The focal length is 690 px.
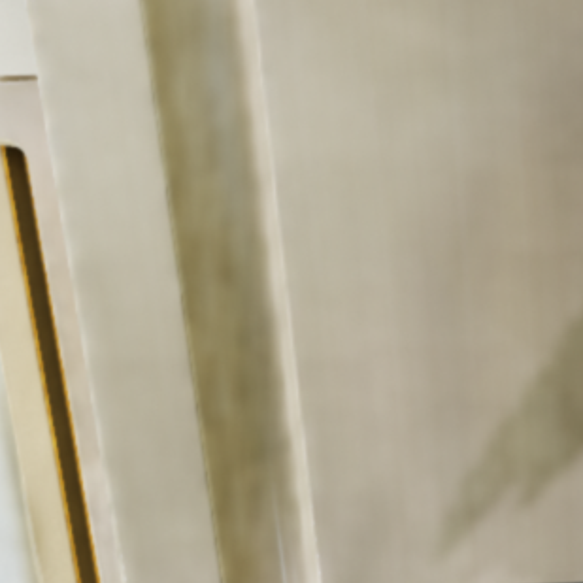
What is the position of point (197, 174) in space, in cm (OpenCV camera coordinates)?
(-2.0, -2.5, 15.5)

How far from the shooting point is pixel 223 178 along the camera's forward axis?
0.156 meters

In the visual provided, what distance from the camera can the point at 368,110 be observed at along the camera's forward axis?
151 mm

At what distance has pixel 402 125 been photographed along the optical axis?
153 millimetres

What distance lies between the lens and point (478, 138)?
0.517ft

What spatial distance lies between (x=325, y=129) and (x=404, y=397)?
0.203 feet

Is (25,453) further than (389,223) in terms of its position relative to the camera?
Yes

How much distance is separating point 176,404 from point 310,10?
0.086 meters

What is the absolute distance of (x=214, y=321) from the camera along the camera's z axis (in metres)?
0.157

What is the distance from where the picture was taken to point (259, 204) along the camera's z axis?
0.154 meters

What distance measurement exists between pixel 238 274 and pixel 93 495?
0.260 meters

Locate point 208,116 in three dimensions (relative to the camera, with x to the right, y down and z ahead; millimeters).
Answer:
(-18, -38, 155)

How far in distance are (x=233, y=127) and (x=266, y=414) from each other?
65 mm

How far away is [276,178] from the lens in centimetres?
14.7

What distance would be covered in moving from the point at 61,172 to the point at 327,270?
0.186 feet

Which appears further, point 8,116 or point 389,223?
point 8,116

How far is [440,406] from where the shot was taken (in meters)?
0.159

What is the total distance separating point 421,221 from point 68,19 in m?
0.081

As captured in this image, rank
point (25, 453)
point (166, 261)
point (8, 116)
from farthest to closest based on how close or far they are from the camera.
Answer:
point (25, 453), point (8, 116), point (166, 261)

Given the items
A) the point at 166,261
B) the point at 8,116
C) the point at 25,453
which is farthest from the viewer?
the point at 25,453

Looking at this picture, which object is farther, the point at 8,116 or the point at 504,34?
the point at 8,116

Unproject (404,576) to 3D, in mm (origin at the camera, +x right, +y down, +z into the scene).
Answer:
(27, 68, 159)

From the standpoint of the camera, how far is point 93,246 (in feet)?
0.458
